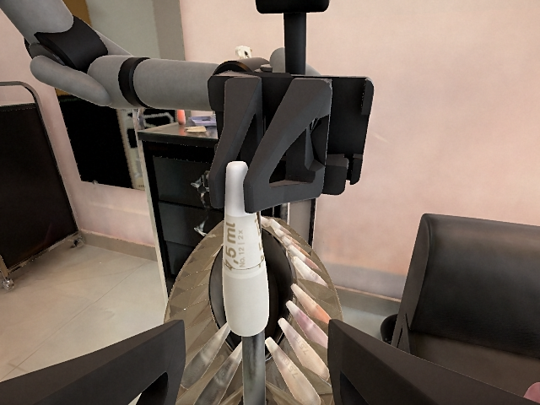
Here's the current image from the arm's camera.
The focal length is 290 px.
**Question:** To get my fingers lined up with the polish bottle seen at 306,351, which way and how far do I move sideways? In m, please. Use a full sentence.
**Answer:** The TCP must translate sideways to align with the polish bottle seen at 306,351, by 0.047 m right.

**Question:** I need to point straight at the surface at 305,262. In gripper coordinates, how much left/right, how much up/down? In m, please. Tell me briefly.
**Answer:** Move 0.066 m right and 0.132 m down.

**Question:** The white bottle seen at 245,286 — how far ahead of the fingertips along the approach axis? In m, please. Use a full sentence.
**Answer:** In the gripper's forward direction, the gap from the tips to the white bottle seen at 245,286 measures 0.043 m.

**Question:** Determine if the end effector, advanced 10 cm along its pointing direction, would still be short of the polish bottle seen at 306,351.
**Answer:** yes

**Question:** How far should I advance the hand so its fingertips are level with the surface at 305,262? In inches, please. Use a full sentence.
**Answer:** The approach depth from the fingertips to the surface at 305,262 is about 15.7 in.

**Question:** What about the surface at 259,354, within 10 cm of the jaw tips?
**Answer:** no

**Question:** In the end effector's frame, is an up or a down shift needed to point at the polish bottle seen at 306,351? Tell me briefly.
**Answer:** Move the gripper down.

